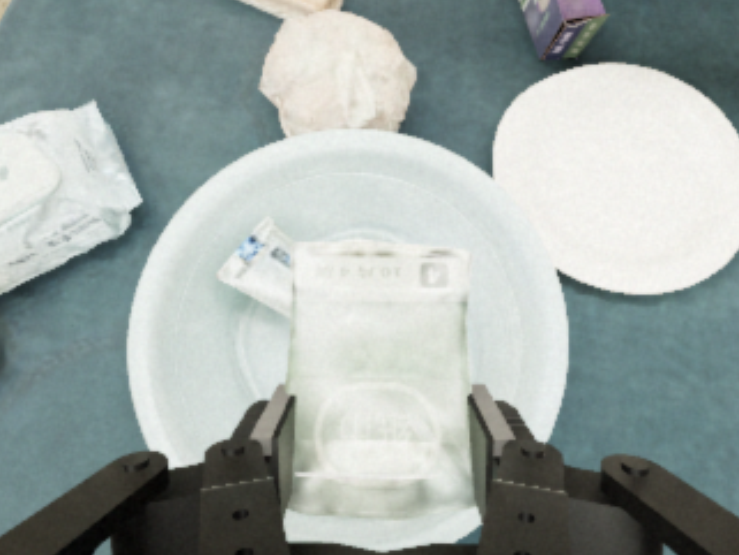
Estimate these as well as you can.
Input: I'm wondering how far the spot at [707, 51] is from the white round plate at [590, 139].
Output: roughly 15.3cm
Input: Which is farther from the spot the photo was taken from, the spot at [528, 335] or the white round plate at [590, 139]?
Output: The white round plate at [590, 139] is deeper.
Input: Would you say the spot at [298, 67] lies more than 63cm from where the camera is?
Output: No.
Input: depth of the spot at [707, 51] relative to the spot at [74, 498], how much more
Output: By about 37.4cm.
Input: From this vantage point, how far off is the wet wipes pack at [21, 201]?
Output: Its depth is about 35.2cm.
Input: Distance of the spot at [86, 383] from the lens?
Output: 38.8cm or so.
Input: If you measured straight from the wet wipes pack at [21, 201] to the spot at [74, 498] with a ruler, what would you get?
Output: Close to 33.7cm.
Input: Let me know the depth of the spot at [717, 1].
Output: Roughly 48.1cm from the viewpoint.
